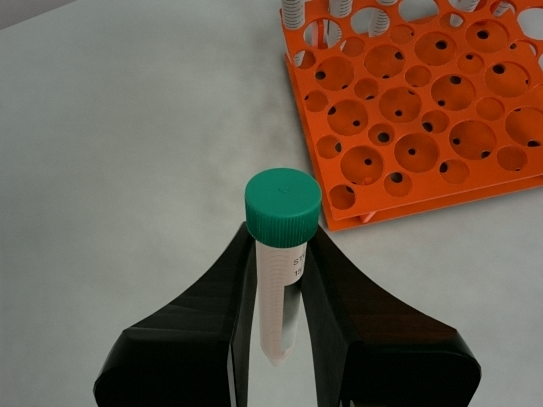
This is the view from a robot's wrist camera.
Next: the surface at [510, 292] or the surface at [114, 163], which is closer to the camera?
The surface at [510, 292]
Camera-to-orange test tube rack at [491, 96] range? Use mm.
216mm
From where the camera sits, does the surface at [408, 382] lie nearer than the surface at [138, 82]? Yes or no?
Yes
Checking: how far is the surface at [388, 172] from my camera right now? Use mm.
211mm
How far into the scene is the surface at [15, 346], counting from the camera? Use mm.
270mm
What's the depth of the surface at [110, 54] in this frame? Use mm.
334mm
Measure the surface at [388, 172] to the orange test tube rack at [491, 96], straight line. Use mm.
87mm
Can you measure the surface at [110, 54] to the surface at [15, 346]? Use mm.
285mm
